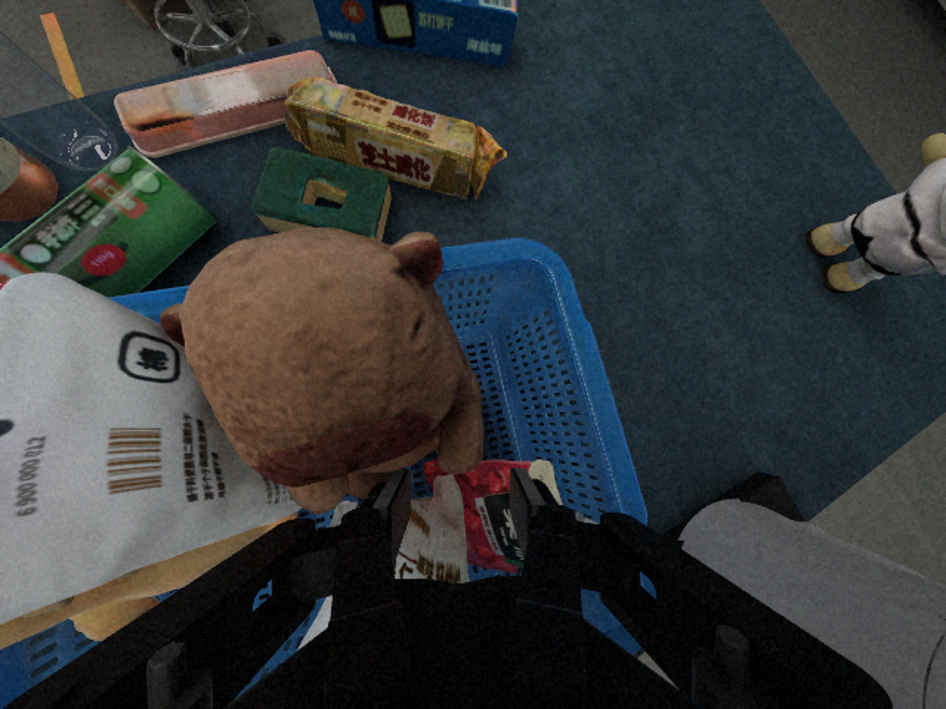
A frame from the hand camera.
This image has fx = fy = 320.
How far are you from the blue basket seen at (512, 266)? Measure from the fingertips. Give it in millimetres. ~153mm
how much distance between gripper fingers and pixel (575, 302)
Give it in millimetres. ~147mm
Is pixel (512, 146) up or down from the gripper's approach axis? Up
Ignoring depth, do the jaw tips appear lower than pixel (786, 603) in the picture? Nope
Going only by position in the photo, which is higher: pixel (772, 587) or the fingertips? The fingertips
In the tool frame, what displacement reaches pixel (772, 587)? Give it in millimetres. Right: 214mm; down: 100mm; forward: 69mm
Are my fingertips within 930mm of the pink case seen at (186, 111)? Yep
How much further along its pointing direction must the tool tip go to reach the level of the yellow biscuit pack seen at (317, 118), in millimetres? ~145mm
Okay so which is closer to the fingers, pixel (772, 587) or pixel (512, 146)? Pixel (772, 587)
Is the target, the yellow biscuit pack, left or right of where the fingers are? Left
